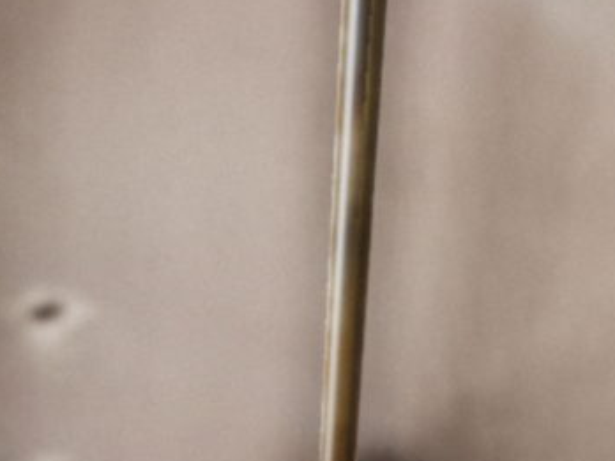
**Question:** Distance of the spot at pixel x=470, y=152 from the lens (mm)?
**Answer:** 96

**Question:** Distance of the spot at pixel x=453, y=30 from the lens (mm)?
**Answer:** 91

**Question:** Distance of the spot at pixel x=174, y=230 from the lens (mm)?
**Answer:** 100

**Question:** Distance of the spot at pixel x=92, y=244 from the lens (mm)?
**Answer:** 101

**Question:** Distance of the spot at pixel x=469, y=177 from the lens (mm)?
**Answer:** 97

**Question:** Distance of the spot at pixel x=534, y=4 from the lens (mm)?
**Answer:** 90

